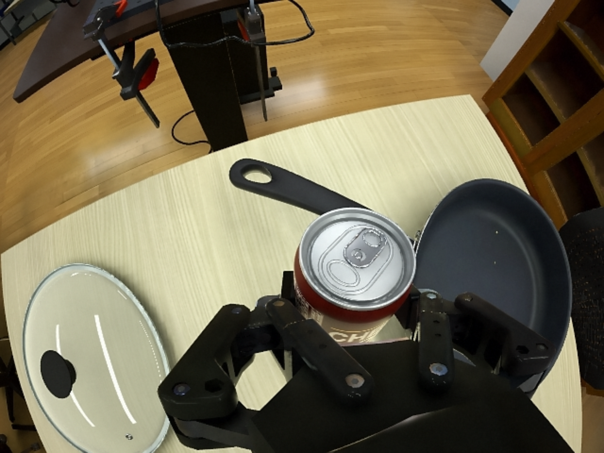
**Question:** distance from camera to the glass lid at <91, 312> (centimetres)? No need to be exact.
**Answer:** 24 cm

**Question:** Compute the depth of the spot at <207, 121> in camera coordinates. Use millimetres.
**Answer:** 569 mm

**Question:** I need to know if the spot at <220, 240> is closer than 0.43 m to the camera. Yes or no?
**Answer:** Yes

